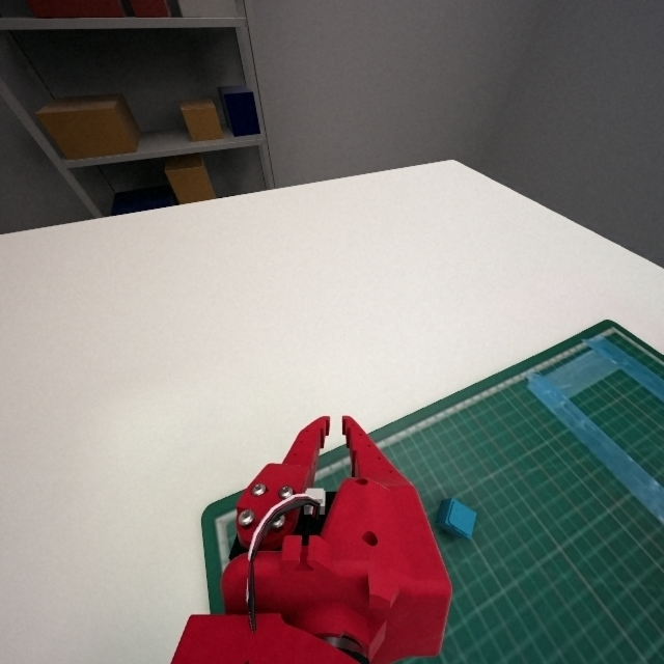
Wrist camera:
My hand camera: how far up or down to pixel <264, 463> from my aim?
down: 53 millimeters

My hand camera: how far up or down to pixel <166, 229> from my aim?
up: 149 millimeters

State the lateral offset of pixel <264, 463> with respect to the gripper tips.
left: 45 millimeters

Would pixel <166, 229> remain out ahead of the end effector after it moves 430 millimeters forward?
no

